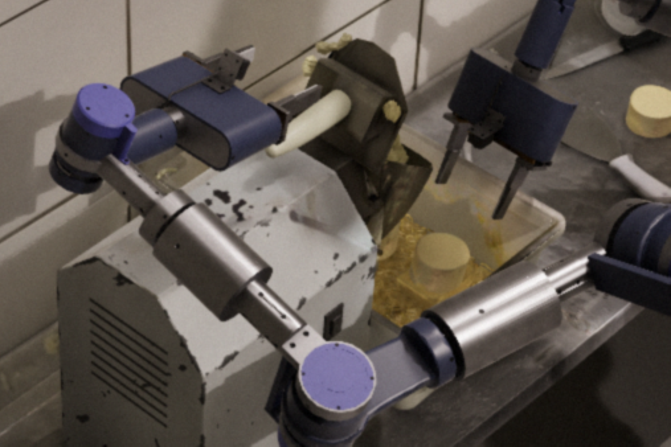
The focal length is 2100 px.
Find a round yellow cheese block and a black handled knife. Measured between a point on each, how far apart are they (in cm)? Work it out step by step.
Round yellow cheese block: pixel (645, 110), depth ≈ 306.0 cm
Black handled knife: pixel (564, 69), depth ≈ 318.8 cm
Gap in the image plane ≈ 11.9 cm
Depth gap = 318.8 - 306.0 = 12.8 cm
Distance = √(gap in the image plane² + depth gap²) = √(11.9² + 12.8²) = 17.5 cm
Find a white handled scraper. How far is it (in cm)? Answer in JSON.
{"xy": [601, 142], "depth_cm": 306.1}
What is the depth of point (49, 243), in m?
2.67
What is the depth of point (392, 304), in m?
2.72
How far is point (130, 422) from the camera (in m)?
2.45
